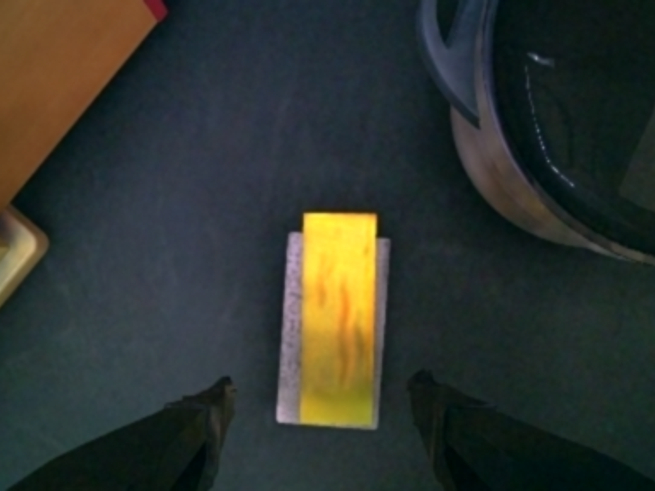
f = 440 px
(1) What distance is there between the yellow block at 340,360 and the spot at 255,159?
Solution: ~3.4 in
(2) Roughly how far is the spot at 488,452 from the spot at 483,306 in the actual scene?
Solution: ~3.8 in
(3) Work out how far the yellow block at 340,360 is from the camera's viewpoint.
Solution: ~6.0 in
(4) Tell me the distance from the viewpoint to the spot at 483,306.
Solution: ~7.2 in
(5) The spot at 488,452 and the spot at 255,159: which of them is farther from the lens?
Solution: the spot at 255,159
